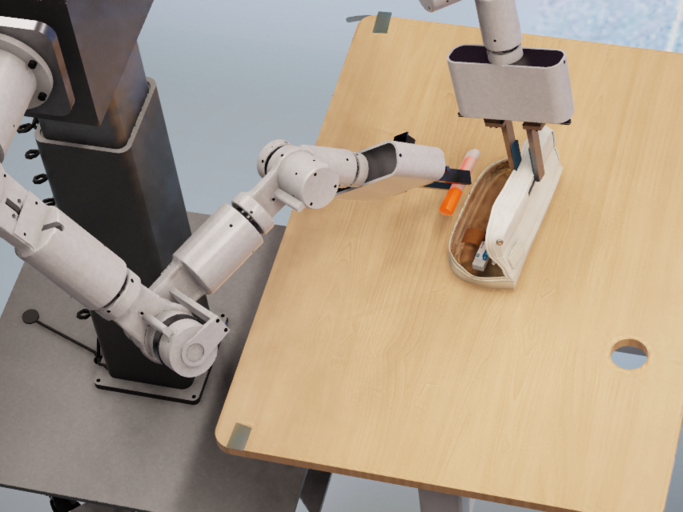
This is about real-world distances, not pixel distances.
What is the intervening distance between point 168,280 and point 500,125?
0.504 m

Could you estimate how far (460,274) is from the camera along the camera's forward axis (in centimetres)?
288.2

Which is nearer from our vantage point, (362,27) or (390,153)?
(390,153)

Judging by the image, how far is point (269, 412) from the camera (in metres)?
2.783

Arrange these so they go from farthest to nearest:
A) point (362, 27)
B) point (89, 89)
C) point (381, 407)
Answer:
point (362, 27), point (381, 407), point (89, 89)

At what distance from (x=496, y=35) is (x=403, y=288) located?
398 millimetres

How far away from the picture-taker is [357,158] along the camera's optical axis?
2.769m

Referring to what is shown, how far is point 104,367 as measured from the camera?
3.319 metres

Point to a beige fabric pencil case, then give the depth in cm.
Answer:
(491,202), 296.5 cm

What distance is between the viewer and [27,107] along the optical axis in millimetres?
2580

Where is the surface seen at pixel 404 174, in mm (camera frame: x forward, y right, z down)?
(2746, 83, -107)

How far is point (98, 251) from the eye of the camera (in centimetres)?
246.9

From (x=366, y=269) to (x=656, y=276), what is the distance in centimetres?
39.8

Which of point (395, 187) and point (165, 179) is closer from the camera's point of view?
point (395, 187)

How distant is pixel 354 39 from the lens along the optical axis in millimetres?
3185

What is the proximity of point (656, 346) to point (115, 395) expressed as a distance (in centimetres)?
93.0

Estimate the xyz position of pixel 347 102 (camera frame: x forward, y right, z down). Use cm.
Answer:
(310.9, 0.8, -22.9)

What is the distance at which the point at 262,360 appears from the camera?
283.6cm
